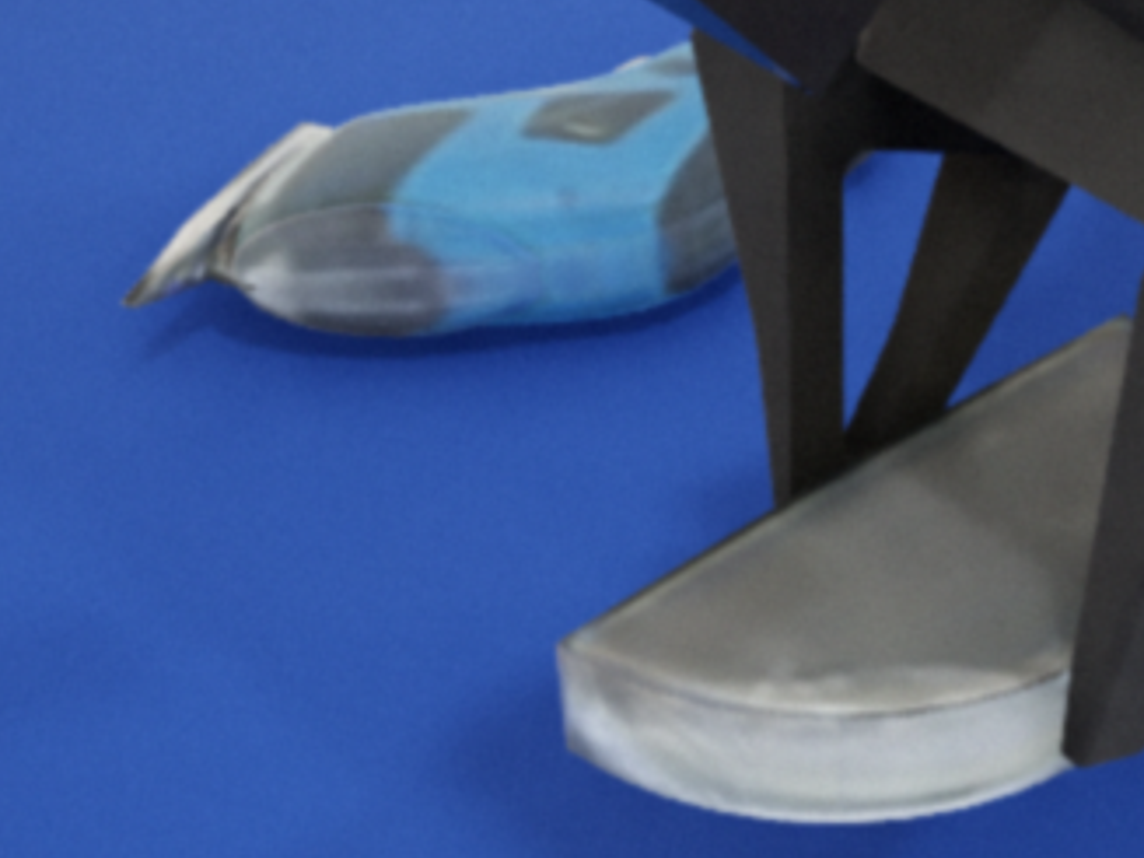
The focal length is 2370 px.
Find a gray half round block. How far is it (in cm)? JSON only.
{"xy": [680, 688], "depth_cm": 29.3}
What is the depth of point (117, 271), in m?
0.489
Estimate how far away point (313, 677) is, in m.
0.389
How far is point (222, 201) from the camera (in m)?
0.467
